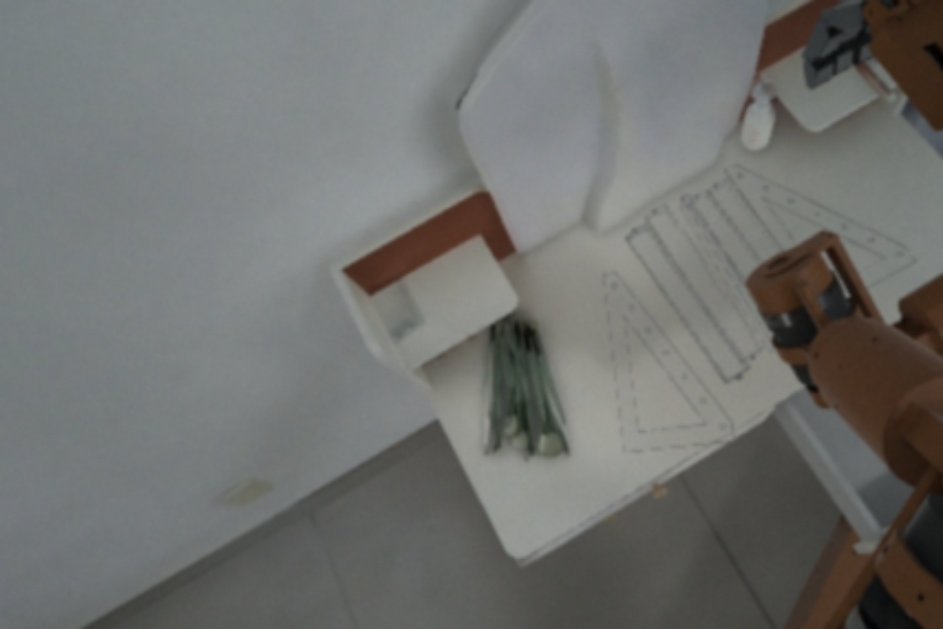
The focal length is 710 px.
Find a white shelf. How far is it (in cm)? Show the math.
Pixel: (478, 292)
Opposite edges: (389, 334), (501, 269)
Size in the image = √((501 - 389)² + (334 - 269)²) = 129 px
Physical size ≈ 16.7 cm
Distance = focal length × physical size / size in the image = 710 × 16.7 / 129 = 91.9 cm
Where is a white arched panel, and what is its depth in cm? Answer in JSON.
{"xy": [548, 124], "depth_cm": 80.2}
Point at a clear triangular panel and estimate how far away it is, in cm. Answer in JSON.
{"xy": [701, 402], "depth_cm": 93.6}
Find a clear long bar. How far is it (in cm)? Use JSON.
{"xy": [745, 224], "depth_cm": 101.5}
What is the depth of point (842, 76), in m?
0.961
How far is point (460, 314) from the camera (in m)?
0.911
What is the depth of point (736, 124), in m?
1.068
